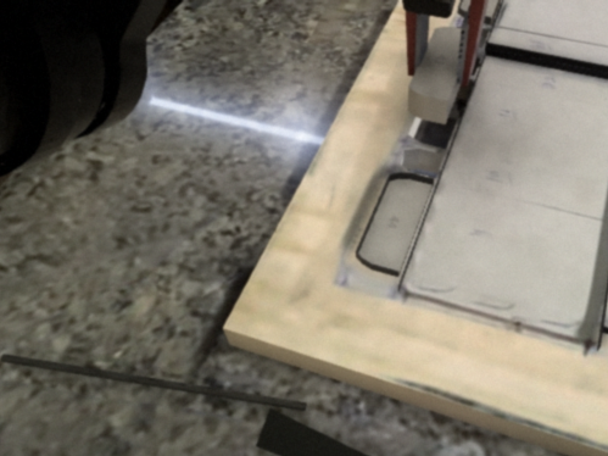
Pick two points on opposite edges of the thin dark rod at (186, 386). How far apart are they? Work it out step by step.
True span: about 15.9 cm
Opposite edges: (1, 357), (305, 406)
Apparent span = sqrt((305 - 1)^2 + (406 - 357)^2) = 308 px
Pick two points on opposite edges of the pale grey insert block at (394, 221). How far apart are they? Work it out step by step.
True span: about 2.7 cm
Opposite edges: (373, 213), (416, 229)
Apparent span = sqrt((416 - 373)^2 + (229 - 213)^2) = 46 px
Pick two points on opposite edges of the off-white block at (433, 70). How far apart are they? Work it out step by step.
True span: about 2.5 cm
Opposite edges: (420, 65), (458, 80)
Apparent span = sqrt((458 - 420)^2 + (80 - 65)^2) = 41 px
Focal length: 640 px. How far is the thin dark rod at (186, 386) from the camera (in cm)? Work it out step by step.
Distance from the camera = focal length * true span / apparent span = 640 * 15.9 / 308 = 33.0 cm
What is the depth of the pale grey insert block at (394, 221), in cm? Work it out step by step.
Distance from the camera = focal length * true span / apparent span = 640 * 2.7 / 46 = 37.6 cm
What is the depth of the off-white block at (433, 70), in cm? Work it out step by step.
Distance from the camera = focal length * true span / apparent span = 640 * 2.5 / 41 = 39.0 cm
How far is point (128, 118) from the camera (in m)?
0.43
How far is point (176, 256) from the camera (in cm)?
36.6
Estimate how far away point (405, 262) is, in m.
0.34
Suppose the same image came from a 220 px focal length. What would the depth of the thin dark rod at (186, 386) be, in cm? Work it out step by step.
Distance from the camera = focal length * true span / apparent span = 220 * 15.9 / 308 = 11.4 cm
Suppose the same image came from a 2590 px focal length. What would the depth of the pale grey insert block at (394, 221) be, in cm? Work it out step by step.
Distance from the camera = focal length * true span / apparent span = 2590 * 2.7 / 46 = 152.0 cm
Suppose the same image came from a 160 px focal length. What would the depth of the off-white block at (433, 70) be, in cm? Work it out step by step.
Distance from the camera = focal length * true span / apparent span = 160 * 2.5 / 41 = 9.8 cm
